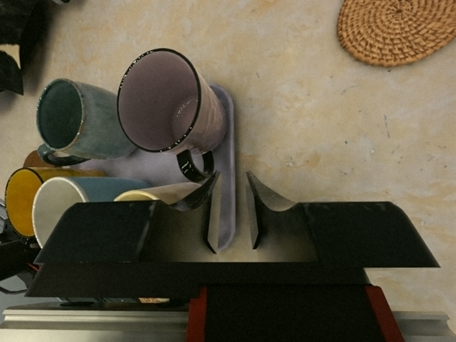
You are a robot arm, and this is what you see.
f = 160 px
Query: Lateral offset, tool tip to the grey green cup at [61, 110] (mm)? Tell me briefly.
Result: Looks like 225 mm left.
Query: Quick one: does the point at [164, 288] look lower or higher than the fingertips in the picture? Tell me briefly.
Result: In the picture, the point at [164, 288] appears lower than the fingertips.
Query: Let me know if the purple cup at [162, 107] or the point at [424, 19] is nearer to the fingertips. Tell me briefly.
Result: Looks like the purple cup at [162, 107].
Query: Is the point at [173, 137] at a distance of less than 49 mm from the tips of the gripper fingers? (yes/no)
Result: No
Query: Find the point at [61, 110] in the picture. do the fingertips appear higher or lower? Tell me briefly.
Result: The fingertips are lower in the picture.
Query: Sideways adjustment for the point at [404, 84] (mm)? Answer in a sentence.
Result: It comes to 176 mm right.
